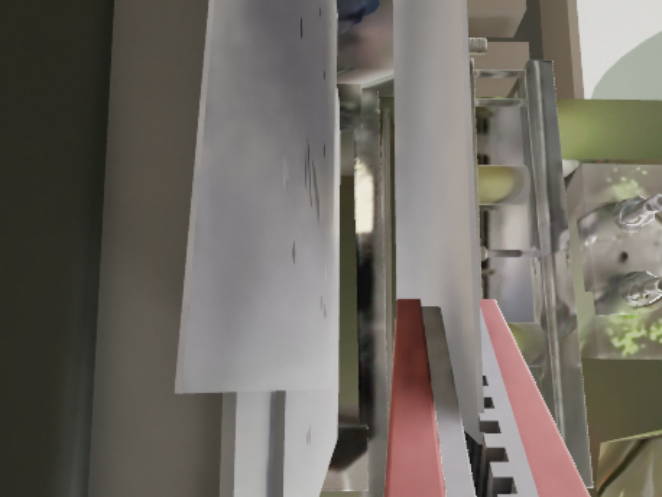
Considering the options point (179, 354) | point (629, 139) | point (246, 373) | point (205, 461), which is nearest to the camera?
point (179, 354)

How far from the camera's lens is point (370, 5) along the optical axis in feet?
1.532

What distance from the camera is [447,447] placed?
63 millimetres

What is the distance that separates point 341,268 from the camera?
0.703 m

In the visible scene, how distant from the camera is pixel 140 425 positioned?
0.128 metres

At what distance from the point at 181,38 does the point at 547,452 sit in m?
0.119

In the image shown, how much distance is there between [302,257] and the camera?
192mm

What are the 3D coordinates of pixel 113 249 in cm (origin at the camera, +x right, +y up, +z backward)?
(-4.8, 0.0, -13.2)

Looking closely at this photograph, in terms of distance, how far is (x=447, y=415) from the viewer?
0.067 meters

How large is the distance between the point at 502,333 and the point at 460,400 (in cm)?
1.1

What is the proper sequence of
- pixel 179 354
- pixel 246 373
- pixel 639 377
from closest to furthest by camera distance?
1. pixel 179 354
2. pixel 246 373
3. pixel 639 377

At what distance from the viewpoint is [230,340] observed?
9.3 cm

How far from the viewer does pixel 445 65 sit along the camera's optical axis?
9.2cm

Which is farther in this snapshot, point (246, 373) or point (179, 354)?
point (246, 373)

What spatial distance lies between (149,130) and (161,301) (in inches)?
1.54

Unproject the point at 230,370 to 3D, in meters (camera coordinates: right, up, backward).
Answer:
(-0.016, -0.019, -0.093)

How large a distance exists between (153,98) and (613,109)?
724mm

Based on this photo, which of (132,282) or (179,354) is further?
(132,282)

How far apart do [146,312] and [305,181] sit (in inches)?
3.36

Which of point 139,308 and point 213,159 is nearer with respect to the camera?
point 213,159

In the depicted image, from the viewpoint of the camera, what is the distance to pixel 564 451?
0.198 feet

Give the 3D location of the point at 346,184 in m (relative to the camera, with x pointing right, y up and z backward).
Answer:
(0.020, 0.082, -0.718)

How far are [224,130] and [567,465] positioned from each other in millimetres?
65
